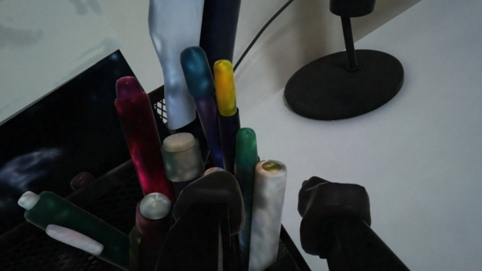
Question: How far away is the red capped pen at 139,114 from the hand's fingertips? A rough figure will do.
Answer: 4cm

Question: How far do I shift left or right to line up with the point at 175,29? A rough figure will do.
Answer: 2cm left

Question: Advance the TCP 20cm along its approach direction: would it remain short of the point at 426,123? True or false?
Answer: false

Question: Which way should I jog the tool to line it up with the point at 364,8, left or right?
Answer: right

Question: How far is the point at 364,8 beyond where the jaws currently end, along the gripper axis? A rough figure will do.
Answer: 22cm

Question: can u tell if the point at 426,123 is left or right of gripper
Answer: right

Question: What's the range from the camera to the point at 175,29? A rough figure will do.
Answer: 8cm

